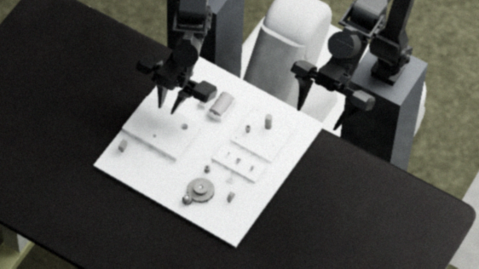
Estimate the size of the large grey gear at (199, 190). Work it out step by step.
Actual size ≈ 6.2 cm
Endpoints: (186, 190), (214, 190)
Size in pixels = 214 - 186 = 28 px
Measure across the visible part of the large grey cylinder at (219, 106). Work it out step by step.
Actual size ≈ 6.0 cm
Endpoints: (214, 113), (230, 94)
Size in pixels = √((230 - 214)² + (113 - 94)²) = 25 px
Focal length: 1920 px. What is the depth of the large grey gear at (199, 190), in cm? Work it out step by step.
Distance from the camera = focal length · actual size / size in pixels = 1920 · 6.2 / 28 = 425.1 cm
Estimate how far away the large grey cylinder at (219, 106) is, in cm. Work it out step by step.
Distance from the camera = focal length · actual size / size in pixels = 1920 · 6.0 / 25 = 460.8 cm
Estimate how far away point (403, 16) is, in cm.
432.5
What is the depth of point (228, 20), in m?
4.723
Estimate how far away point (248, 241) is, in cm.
426.1
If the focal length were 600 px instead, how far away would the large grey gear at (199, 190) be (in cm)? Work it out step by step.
Distance from the camera = focal length · actual size / size in pixels = 600 · 6.2 / 28 = 132.9 cm
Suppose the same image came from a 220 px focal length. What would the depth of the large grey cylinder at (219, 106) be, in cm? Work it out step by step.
Distance from the camera = focal length · actual size / size in pixels = 220 · 6.0 / 25 = 52.8 cm
